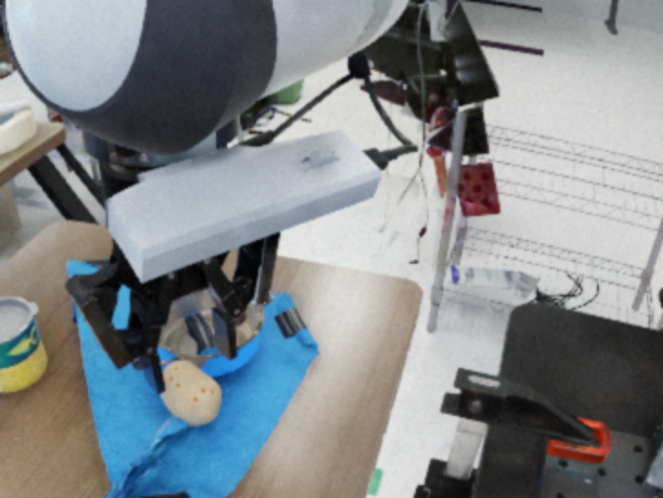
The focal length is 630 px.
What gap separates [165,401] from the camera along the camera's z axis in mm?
451

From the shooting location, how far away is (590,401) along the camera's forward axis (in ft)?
1.334

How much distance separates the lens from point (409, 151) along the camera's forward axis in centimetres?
36.9

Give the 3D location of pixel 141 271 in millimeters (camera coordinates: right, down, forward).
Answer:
(-79, 9, 255)

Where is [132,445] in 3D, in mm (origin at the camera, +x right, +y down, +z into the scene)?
(-142, 142, 424)

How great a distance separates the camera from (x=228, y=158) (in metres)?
0.306

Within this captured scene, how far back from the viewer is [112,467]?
0.403 meters

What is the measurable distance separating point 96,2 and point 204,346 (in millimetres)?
402

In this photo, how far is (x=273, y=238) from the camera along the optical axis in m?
0.410

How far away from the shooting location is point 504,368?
0.434m

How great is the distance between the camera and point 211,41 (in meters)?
0.157

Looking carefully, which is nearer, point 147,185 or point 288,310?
point 147,185

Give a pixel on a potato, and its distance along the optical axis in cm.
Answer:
(193, 403), 43.4 cm

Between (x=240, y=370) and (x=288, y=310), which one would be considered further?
(x=288, y=310)

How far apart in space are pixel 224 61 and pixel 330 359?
0.397 metres

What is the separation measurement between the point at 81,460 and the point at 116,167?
0.234m

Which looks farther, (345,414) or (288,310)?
(288,310)

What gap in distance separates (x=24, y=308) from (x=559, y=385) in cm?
43.3

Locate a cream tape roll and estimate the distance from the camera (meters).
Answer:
(6, 132), 0.570 meters
